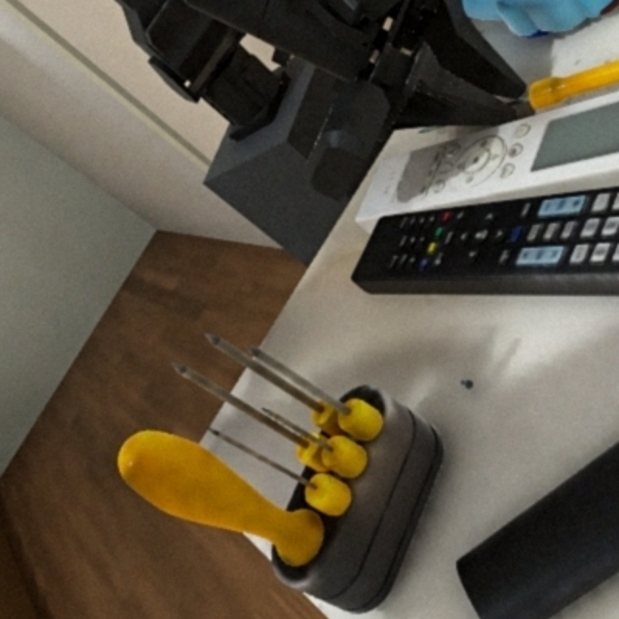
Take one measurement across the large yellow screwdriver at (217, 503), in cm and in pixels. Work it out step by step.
Actual size ≈ 2.4 cm
Endpoints: (207, 524), (234, 470)
Size in pixels = √((234 - 207)² + (524 - 470)²) = 60 px
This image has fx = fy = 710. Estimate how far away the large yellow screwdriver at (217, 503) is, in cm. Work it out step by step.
Depth = focal length · actual size / size in pixels = 710 · 2.4 / 60 = 28.4 cm
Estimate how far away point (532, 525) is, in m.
0.275
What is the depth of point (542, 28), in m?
0.435
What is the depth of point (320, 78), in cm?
70.1
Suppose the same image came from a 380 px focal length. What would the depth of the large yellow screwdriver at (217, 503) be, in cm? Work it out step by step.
Depth = focal length · actual size / size in pixels = 380 · 2.4 / 60 = 15.2 cm
